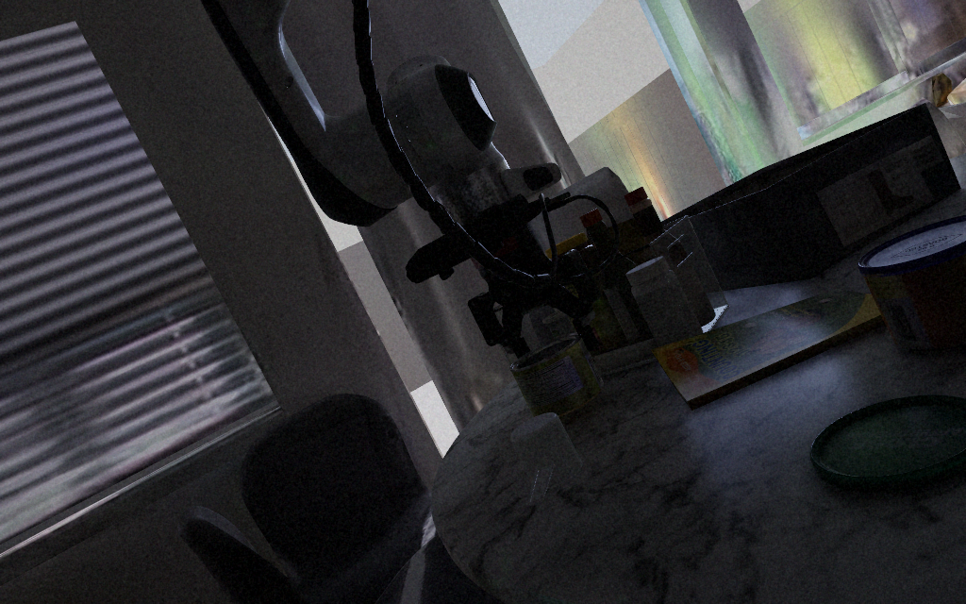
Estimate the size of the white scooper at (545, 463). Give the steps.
Actual span ≈ 6.0 cm
Endpoints: (524, 421), (557, 486)
Apparent span = √((557 - 524)² + (486 - 421)²) = 73 px
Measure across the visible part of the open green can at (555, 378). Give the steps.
Actual span ≈ 8.3 cm
Endpoints: (522, 395), (594, 359)
Apparent span = √((594 - 522)² + (395 - 359)²) = 80 px
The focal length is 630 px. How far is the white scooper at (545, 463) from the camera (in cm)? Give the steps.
Depth = focal length · actual span / apparent span = 630 · 6.0 / 73 = 51.8 cm
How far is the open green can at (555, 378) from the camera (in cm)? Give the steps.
Depth = focal length · actual span / apparent span = 630 · 8.3 / 80 = 65.4 cm
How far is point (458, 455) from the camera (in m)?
0.733
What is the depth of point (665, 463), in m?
0.453
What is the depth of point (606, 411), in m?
0.630
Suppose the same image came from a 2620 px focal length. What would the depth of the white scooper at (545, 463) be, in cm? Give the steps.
Depth = focal length · actual span / apparent span = 2620 · 6.0 / 73 = 215.3 cm
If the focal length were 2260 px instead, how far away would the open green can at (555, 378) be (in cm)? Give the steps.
Depth = focal length · actual span / apparent span = 2260 · 8.3 / 80 = 234.5 cm
